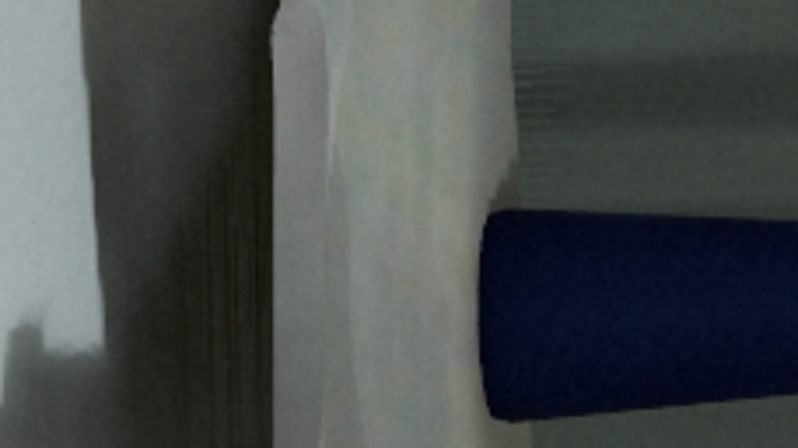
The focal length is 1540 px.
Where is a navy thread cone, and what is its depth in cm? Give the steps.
Pixel: (607, 344)
Edges: (682, 217), (682, 405)
Apparent span = 405 - 217 = 188 px
Actual span: about 5.0 cm
Distance = focal length * actual span / apparent span = 1540 * 5.0 / 188 = 41.0 cm
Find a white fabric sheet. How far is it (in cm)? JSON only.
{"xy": [432, 78], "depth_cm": 39.9}
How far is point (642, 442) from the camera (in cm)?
158.8
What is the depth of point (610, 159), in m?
1.585
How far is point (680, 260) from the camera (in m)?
0.401
